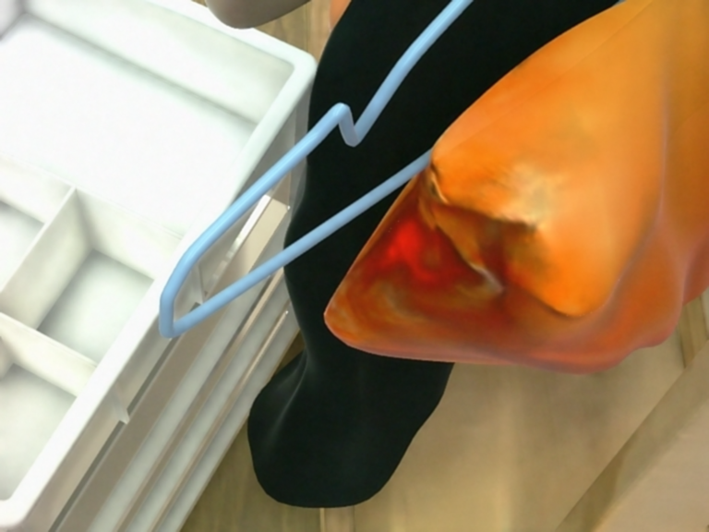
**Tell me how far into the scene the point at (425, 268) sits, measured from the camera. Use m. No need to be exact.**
0.44

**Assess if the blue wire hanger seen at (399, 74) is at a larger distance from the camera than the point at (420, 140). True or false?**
False.

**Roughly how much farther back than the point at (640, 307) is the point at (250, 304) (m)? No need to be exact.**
0.16

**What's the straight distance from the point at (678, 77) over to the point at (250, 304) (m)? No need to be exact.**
0.25

